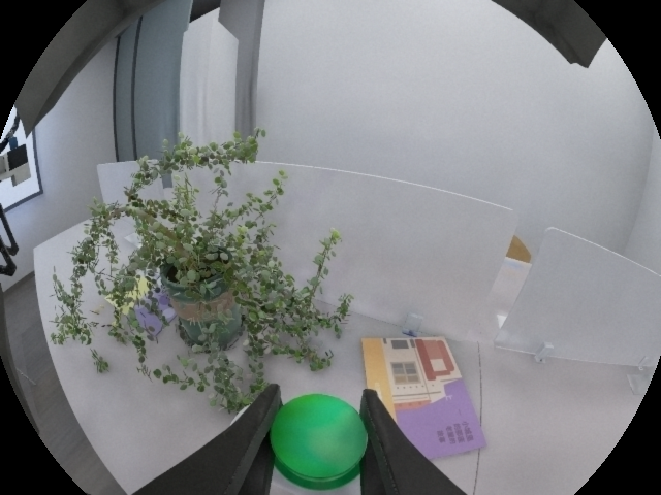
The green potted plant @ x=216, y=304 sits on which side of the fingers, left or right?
left

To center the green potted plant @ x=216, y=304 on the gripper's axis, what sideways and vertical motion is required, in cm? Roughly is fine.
20 to the left; 12 down

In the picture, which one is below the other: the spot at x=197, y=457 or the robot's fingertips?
the spot at x=197, y=457

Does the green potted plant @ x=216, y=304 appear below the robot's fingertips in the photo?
no

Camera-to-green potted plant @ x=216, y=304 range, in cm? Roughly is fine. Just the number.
37

